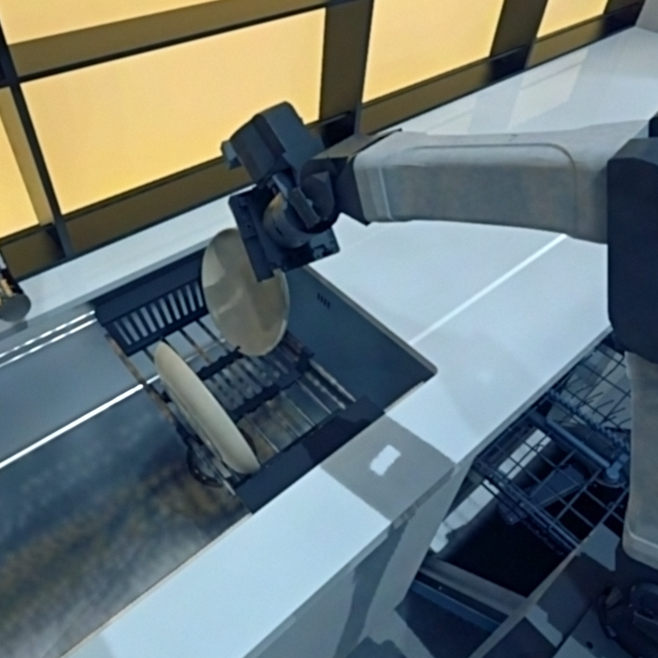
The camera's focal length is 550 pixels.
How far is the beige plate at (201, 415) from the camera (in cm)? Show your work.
True size ≈ 17.6 cm
Edge pixels: (155, 351), (250, 473)
Apparent size = √((250 − 155)² + (473 − 351)²) = 155 px
Distance from the camera = focal length × true size / apparent size = 550 × 17.6 / 155 = 62.5 cm
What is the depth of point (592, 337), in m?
0.77
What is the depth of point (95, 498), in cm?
82.3
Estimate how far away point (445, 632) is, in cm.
124.7
